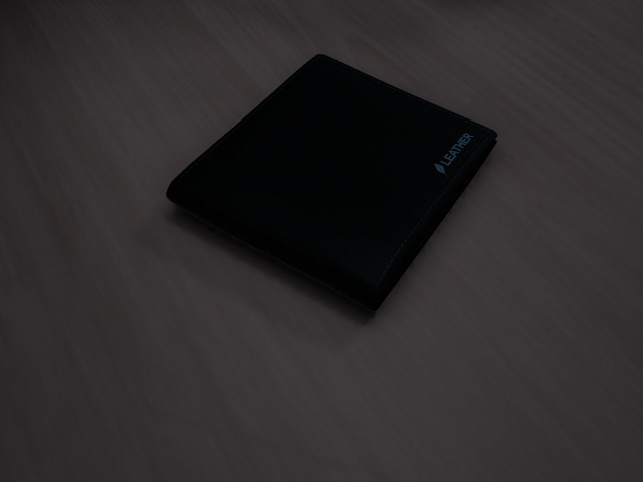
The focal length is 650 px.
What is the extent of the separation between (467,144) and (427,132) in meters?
0.018

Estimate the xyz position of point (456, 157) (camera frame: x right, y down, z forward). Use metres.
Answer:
(0.057, -0.036, 0.275)

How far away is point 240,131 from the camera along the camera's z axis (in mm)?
284

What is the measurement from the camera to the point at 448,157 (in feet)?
0.902

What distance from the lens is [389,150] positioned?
0.277 meters

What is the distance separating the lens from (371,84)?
0.308 metres

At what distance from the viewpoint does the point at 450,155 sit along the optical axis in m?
0.276

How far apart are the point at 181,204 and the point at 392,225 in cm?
8.6

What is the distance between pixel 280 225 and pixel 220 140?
0.185 ft

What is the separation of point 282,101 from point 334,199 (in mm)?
66

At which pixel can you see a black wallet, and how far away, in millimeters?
(390,161), 272 millimeters

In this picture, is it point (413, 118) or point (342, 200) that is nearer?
point (342, 200)

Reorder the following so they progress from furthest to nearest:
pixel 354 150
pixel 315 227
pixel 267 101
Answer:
1. pixel 267 101
2. pixel 354 150
3. pixel 315 227

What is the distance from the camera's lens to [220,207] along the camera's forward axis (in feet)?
0.839

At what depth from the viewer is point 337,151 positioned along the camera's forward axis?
276 millimetres

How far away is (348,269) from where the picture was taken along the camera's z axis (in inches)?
9.25

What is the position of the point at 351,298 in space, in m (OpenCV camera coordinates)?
(0.011, 0.021, 0.238)
